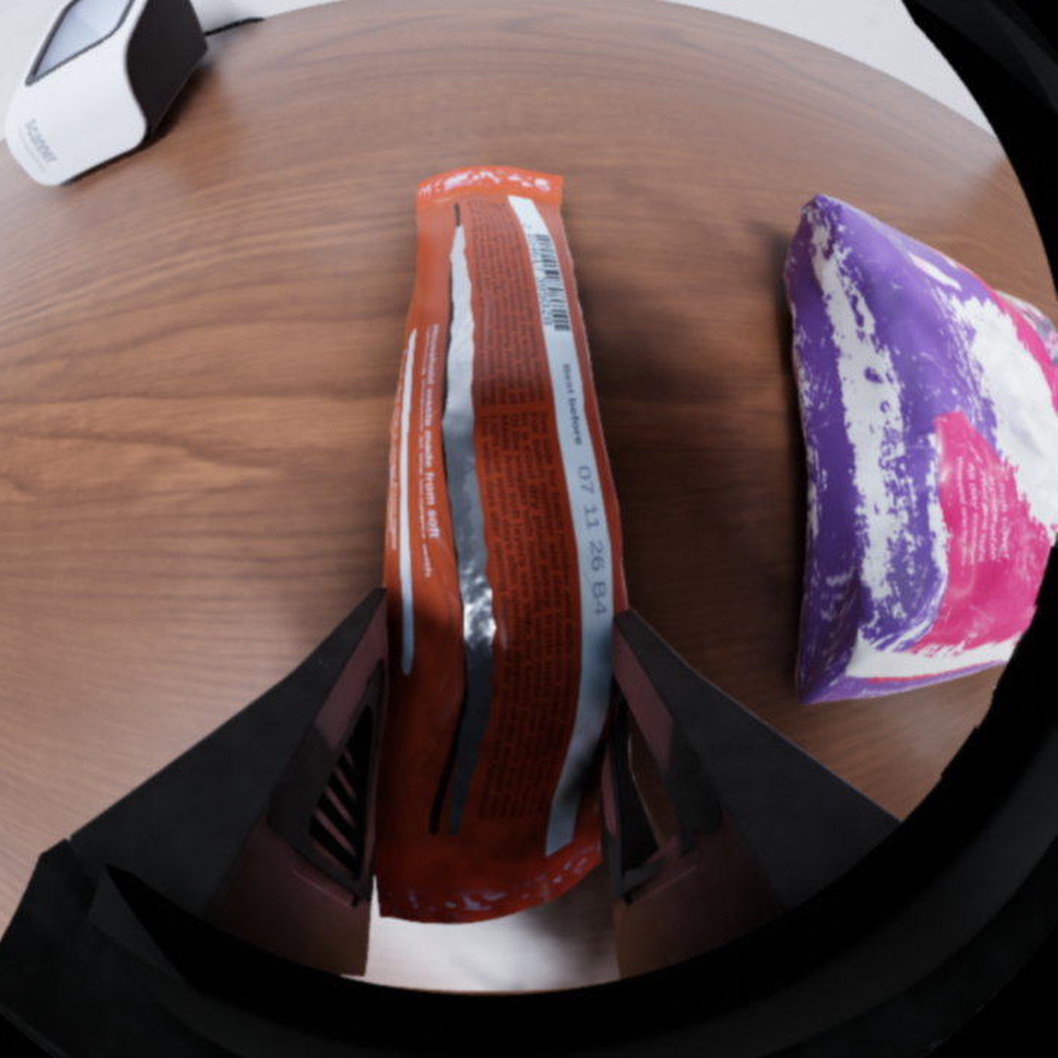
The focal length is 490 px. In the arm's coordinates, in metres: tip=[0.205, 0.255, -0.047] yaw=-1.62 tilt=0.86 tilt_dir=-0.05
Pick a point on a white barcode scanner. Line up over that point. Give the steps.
White barcode scanner: pixel (123, 80)
Spot straight below the gripper: (492, 612)
Error right in the image ≈ -0.171 m
Error up in the image ≈ 0.214 m
Image right, in the arm's axes = (cos(yaw), sin(yaw)) = (cos(-1.62), sin(-1.62)) = (-0.049, -0.999)
Image up, in the arm's axes = (-sin(yaw), cos(yaw)) = (0.999, -0.049)
Move = error right × image right + error up × image up = -0.171 × (-0.049, -0.999) + 0.214 × (0.999, -0.049) = (0.222, 0.160) m
Target = tip + move = (0.205, 0.255) + (0.222, 0.160) = (0.427, 0.415) m
Length of the move = √(0.222² + 0.160²) = 0.274 m
Lined up before moving (within 0.02 m)? 0.274 ≥ 0.02, so no
